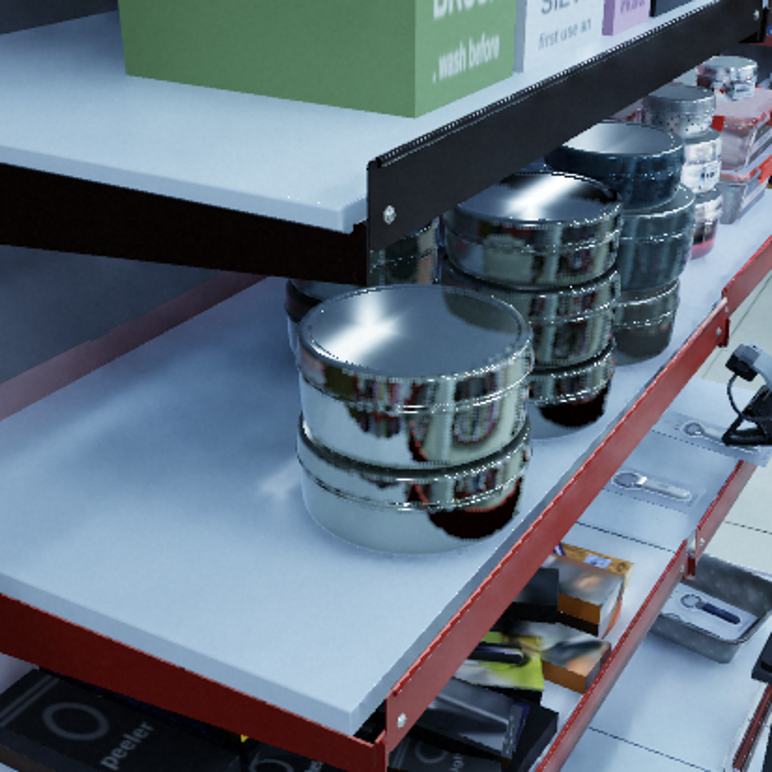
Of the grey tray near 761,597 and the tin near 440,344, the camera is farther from the grey tray.
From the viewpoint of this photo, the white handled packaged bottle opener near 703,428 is 1.7 m away.
